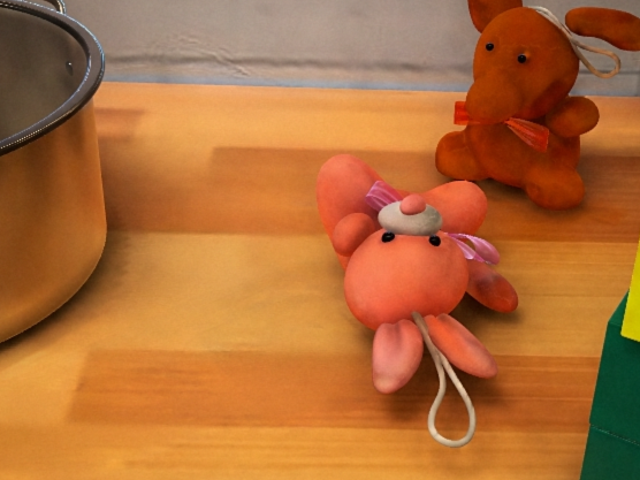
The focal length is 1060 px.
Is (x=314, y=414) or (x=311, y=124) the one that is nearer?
(x=314, y=414)

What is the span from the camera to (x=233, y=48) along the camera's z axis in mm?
438

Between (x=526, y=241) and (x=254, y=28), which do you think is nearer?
(x=526, y=241)

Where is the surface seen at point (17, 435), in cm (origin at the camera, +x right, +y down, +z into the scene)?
(-7.6, 5.0, 27.5)

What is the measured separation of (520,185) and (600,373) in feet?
0.50

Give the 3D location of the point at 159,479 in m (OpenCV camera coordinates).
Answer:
(-0.039, 0.058, 0.262)

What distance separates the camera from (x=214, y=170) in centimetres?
38.7

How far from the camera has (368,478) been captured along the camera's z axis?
0.859ft

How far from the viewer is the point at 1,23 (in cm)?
35.5

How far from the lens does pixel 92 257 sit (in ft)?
1.07

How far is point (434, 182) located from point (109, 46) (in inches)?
5.97

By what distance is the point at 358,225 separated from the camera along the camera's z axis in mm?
296

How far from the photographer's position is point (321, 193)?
12.16 inches

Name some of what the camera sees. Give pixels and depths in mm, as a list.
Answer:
- salmon pink plush toy [411,287]: 281 mm
- orange plush animal [535,86]: 344 mm

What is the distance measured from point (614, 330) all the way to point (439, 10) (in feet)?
0.77

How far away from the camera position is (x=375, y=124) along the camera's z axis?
1.371 feet

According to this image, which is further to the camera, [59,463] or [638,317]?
[59,463]

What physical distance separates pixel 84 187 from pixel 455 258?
0.11 meters
